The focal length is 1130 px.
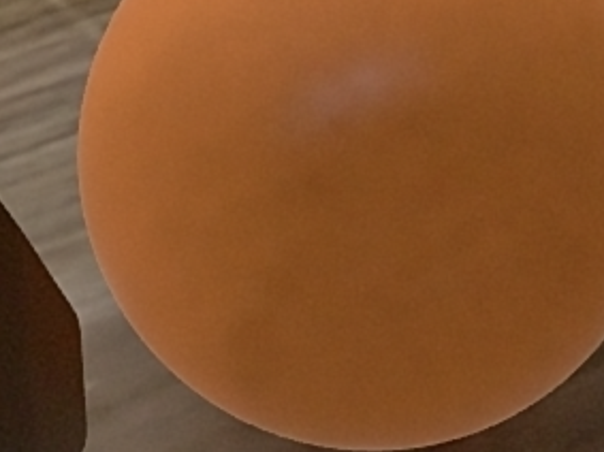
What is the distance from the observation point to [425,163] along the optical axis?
4.34 inches

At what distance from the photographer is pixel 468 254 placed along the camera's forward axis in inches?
4.44

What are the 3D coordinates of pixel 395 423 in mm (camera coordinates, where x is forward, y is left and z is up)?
(127, -11, -22)

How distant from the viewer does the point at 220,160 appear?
11.4 cm

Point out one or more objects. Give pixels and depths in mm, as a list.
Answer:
- orange ball (338, 92): 111 mm

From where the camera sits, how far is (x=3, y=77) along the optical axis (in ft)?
0.67

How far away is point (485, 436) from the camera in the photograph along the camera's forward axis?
0.550 ft

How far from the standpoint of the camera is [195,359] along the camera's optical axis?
0.13 metres

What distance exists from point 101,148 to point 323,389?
0.04 metres

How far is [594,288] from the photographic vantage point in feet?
0.40

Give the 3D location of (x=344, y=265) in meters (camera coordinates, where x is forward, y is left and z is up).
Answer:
(0.113, -0.004, -0.004)

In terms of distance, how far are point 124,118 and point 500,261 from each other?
4.3 centimetres

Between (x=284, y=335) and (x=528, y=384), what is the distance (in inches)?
1.17

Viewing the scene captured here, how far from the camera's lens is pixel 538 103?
11.3 cm

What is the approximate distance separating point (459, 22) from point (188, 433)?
0.275 feet
